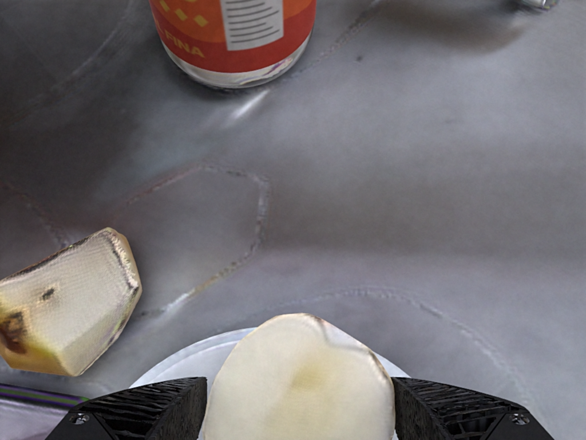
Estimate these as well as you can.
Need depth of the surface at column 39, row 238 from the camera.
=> 0.301 m
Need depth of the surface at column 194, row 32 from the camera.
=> 0.293 m
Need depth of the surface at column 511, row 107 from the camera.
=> 0.336 m
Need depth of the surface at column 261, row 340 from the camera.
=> 0.194 m
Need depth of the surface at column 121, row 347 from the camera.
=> 0.277 m
